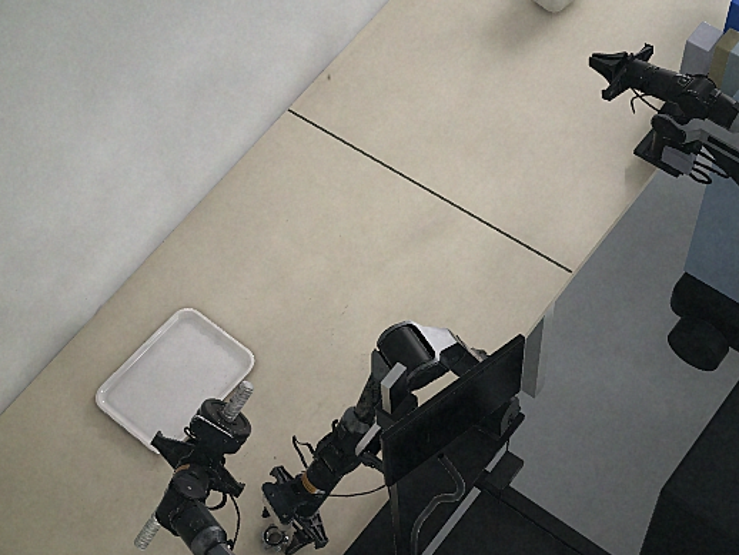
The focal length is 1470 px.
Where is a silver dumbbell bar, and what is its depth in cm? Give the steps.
Location: (238, 404)
Endpoints: (225, 419), (250, 382)
Size in the image = √((250 - 225)² + (419 - 382)²) = 45 px
Physical size ≈ 7.3 cm
Depth = focal length · physical size / size in the image = 1470 · 7.3 / 45 = 238.5 cm
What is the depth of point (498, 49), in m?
3.139
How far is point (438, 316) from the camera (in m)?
2.820
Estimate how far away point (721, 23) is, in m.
3.153
